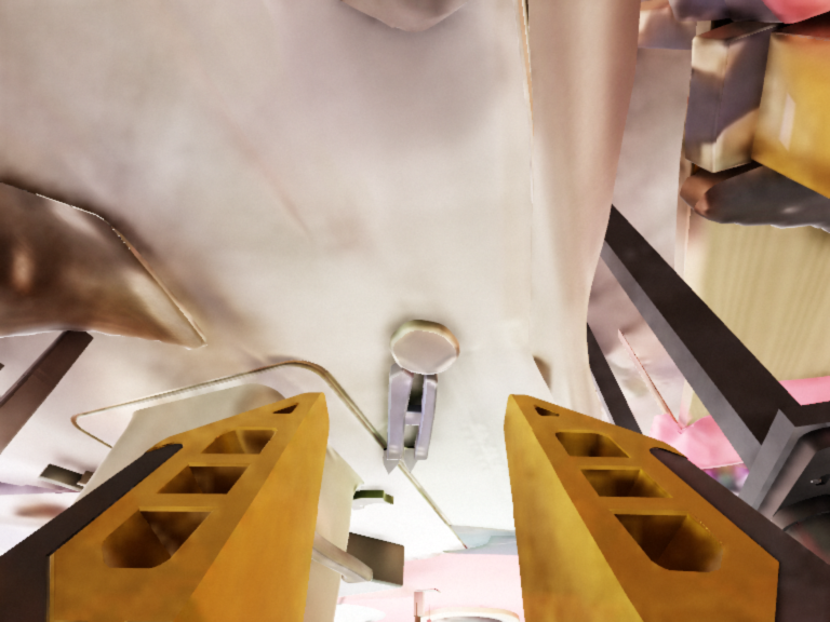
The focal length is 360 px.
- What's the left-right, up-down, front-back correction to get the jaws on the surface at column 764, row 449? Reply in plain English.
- Shift 224 millimeters to the right, 125 millimeters down and 84 millimeters forward.
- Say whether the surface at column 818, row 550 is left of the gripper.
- No.
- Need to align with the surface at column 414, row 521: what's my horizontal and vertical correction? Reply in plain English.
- About 2 millimeters to the left and 238 millimeters down.
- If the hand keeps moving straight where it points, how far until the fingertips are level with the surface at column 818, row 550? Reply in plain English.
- It's 46 millimeters.
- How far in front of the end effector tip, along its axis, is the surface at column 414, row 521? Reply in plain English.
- I'd say 95 millimeters.
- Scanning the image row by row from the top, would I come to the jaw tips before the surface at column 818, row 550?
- Yes.
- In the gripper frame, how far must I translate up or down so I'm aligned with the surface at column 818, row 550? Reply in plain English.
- Just 172 millimeters down.
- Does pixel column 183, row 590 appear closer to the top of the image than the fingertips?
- No.
